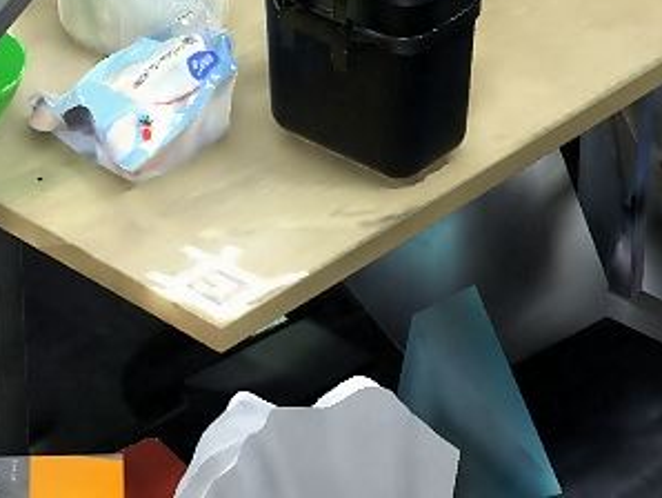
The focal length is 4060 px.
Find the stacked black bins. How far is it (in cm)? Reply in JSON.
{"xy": [345, 107], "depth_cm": 362.1}
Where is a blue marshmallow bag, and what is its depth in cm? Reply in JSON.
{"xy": [149, 83], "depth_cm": 365.5}
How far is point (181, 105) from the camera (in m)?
3.644
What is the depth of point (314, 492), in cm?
320.1
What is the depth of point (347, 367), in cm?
460.3
